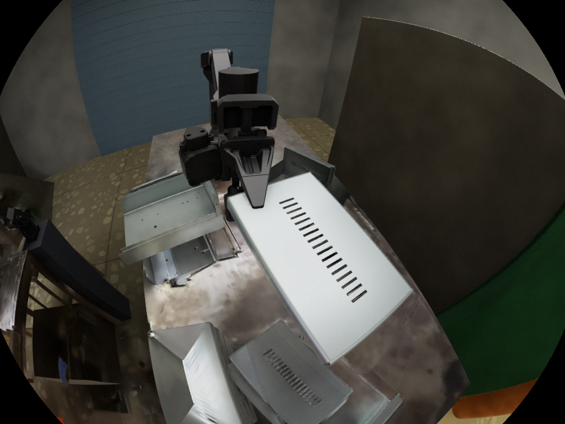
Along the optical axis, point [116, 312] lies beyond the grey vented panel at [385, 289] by 68.1 centimeters.
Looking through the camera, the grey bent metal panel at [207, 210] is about 51.1 centimeters away.
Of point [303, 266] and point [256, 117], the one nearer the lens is point [303, 266].
